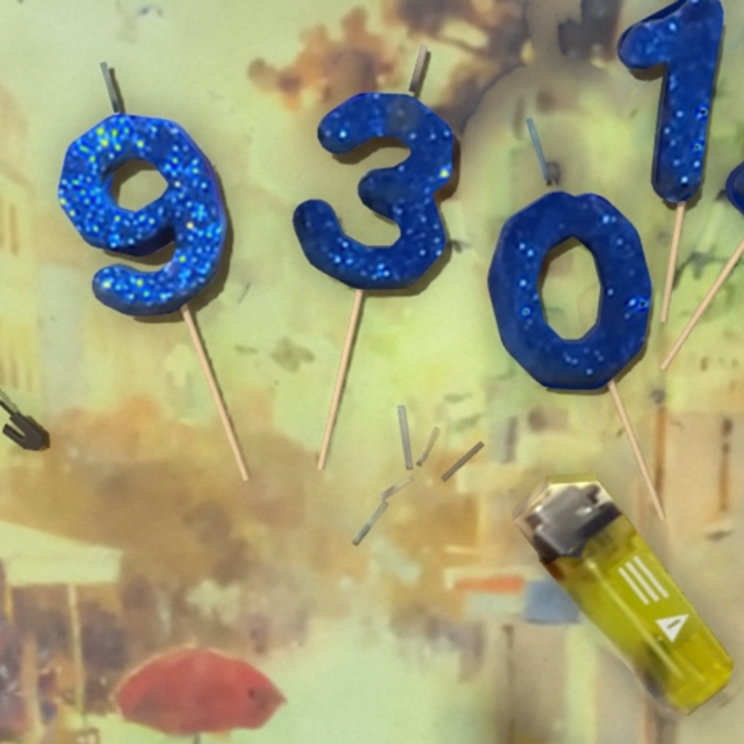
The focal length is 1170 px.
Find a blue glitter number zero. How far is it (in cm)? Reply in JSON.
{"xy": [623, 253], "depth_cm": 31.9}
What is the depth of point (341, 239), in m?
0.318
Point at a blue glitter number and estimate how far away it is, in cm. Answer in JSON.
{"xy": [691, 41], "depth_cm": 30.7}
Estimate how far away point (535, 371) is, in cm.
32.6
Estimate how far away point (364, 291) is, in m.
0.331
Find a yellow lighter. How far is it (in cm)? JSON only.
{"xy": [649, 646], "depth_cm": 34.4}
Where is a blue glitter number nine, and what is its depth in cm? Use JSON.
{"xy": [125, 230], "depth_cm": 31.7}
